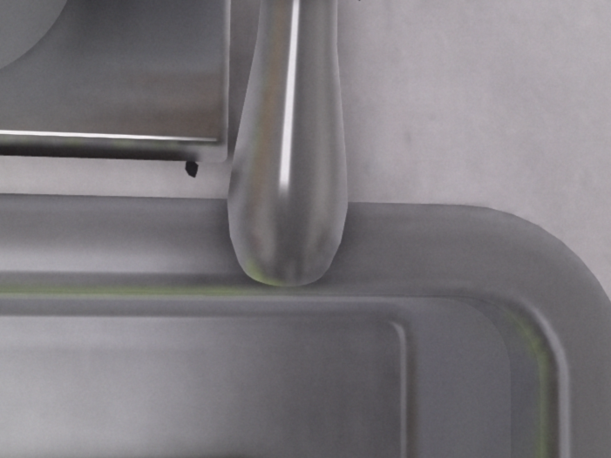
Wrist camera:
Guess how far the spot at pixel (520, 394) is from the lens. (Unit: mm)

Around 133 mm.

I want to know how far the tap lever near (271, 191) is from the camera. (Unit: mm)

Around 93 mm.

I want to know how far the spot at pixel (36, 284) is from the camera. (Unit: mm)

Around 116 mm.

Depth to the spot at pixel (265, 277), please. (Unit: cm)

Around 10.0 cm.

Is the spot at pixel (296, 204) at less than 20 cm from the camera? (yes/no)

Yes.

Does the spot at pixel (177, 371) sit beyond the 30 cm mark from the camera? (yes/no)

No.

